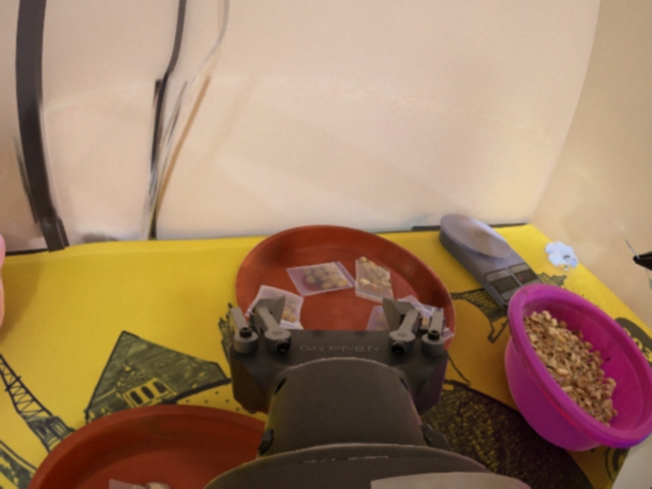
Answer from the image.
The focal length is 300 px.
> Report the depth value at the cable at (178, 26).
roughly 22.6 centimetres
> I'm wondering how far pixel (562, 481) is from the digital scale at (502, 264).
roughly 36.1 centimetres
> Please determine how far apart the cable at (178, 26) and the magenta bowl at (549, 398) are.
roughly 48.9 centimetres
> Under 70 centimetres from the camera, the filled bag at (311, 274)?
yes
